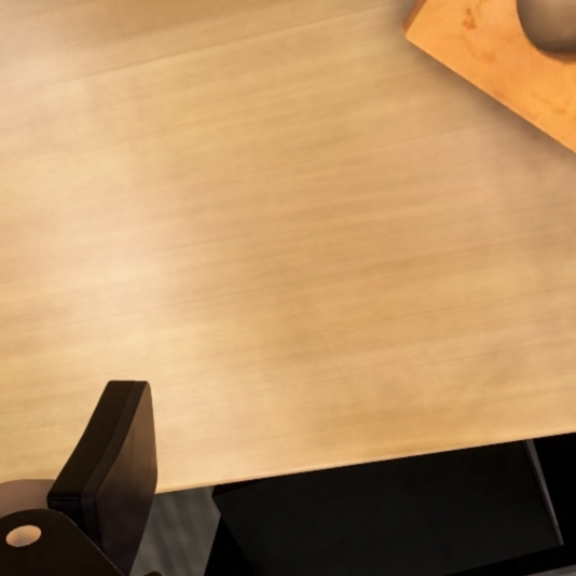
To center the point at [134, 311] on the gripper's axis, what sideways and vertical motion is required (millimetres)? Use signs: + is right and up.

(-85, -44)

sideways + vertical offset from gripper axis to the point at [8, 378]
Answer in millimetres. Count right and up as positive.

(-142, -76)

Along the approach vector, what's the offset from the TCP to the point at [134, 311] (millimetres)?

154

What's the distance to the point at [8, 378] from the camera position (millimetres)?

334

